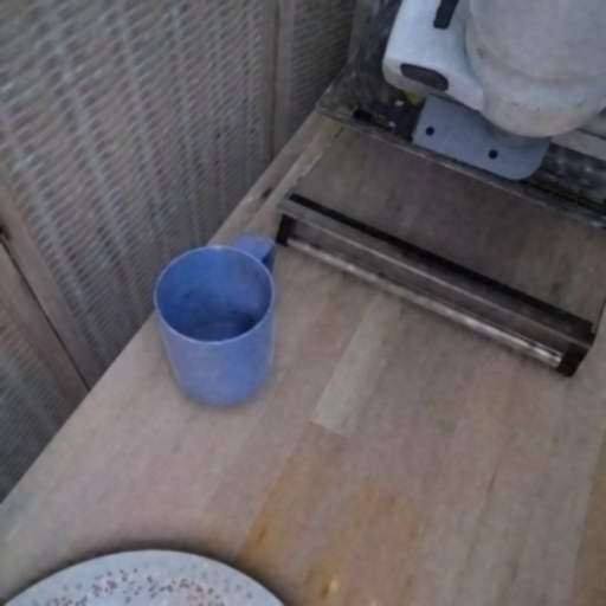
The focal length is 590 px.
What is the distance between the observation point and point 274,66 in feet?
2.306

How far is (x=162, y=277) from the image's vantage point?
15.92 inches

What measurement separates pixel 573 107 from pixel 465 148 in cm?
10.5

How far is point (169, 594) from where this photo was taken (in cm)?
37.3

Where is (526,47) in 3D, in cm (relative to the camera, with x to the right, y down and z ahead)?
(9.2, -10.5, 24.2)

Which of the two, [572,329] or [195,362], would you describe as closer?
[195,362]

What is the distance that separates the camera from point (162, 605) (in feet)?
1.217

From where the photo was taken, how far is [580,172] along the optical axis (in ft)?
1.524

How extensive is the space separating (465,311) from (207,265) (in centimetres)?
22.3

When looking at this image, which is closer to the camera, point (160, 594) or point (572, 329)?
point (160, 594)

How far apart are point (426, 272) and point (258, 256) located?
0.154 metres

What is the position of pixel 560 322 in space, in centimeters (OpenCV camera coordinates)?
(20.8, 1.6, 47.5)

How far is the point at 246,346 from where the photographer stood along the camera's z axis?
39.1 cm

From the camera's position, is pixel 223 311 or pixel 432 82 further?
pixel 223 311

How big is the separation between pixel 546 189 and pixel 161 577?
47.7cm

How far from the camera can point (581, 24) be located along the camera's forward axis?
8.45 inches

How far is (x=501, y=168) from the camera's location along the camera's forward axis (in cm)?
39.3
